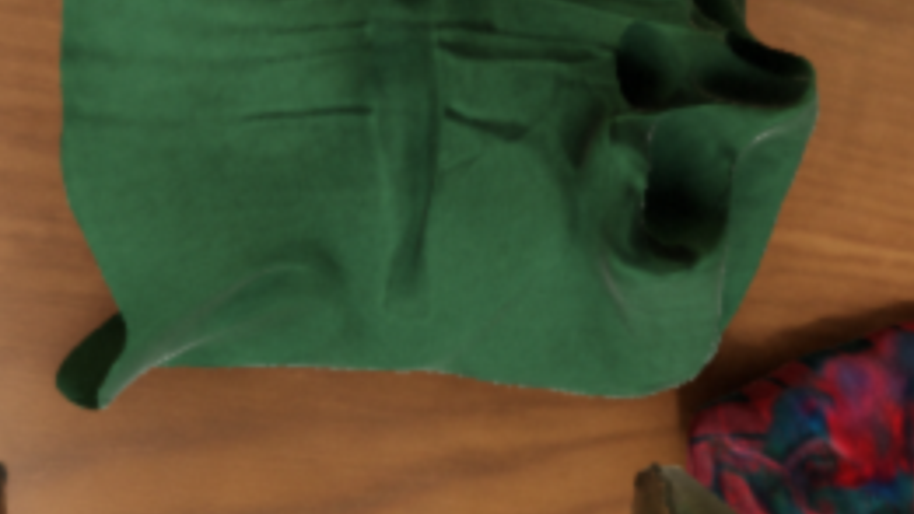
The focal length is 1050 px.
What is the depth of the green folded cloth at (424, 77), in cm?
22.4
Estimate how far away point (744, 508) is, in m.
0.276
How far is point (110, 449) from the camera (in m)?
0.270
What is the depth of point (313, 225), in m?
0.240
